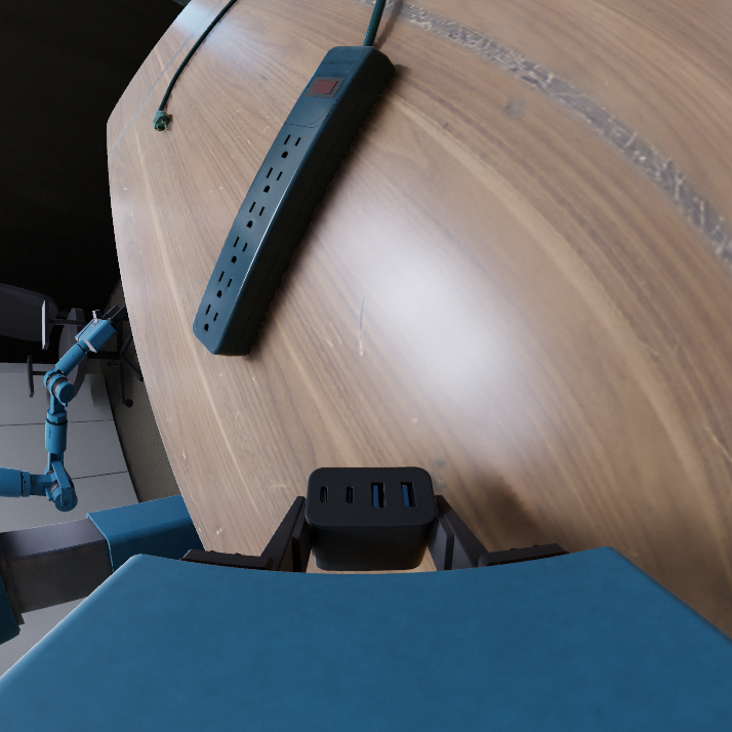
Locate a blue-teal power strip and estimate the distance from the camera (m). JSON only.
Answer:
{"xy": [310, 132], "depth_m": 0.228}

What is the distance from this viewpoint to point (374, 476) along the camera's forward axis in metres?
0.159

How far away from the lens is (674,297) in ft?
0.483

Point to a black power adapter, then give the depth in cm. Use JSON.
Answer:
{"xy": [376, 500], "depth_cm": 14.9}

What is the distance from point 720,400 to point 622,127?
15.7cm

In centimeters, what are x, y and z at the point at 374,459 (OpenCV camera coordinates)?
(0.6, 5.9, 23.5)

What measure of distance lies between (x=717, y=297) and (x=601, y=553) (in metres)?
0.151

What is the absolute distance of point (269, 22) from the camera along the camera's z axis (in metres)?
0.324

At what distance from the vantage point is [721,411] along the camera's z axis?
13.2 centimetres

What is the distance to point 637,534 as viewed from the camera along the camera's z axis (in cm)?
15.1

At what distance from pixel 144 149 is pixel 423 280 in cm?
53.6

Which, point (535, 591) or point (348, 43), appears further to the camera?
point (348, 43)

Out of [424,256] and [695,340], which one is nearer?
[695,340]

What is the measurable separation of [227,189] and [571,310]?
0.318 metres

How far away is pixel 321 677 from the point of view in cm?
4.8

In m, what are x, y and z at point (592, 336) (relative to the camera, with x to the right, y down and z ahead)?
(0.115, -0.015, 0.171)

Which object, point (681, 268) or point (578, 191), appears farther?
point (578, 191)

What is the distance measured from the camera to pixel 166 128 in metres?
0.412

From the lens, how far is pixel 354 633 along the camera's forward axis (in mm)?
60
